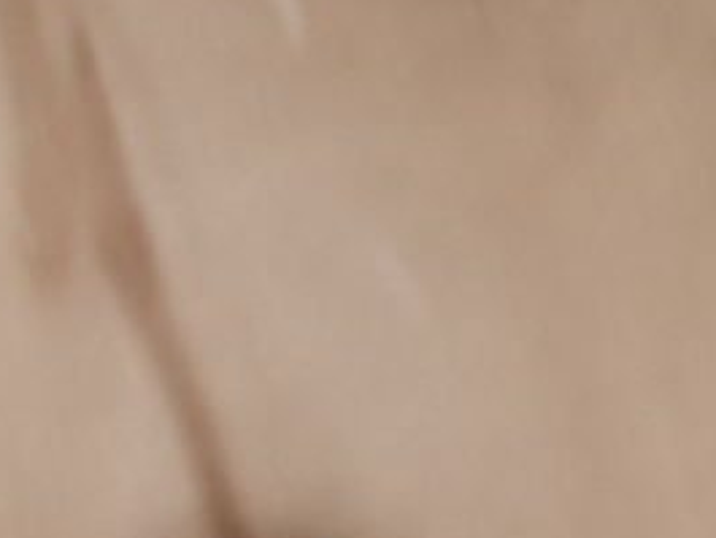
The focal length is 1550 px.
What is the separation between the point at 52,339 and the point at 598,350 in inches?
2.34

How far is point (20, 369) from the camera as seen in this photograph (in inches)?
6.59

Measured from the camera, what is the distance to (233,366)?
6.62 inches

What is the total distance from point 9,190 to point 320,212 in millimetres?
34

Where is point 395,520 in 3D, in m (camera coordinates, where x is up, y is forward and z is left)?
(-0.027, 0.165, -0.004)

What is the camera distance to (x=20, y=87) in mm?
174

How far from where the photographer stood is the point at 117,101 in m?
0.174

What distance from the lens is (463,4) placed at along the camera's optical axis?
17.8cm

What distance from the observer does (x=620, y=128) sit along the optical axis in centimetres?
17.5

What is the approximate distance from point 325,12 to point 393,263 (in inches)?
1.16

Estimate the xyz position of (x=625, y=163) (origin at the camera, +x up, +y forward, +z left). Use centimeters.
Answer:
(1.2, 17.4, -3.0)

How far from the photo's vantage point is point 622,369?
0.169 meters

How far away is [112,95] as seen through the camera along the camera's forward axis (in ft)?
0.571

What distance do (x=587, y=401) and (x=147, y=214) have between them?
5.2 centimetres

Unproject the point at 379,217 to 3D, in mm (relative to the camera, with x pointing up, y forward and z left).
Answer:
(6, 172, -2)

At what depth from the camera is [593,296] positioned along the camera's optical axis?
17.1 cm

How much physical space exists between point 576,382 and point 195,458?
4.2cm
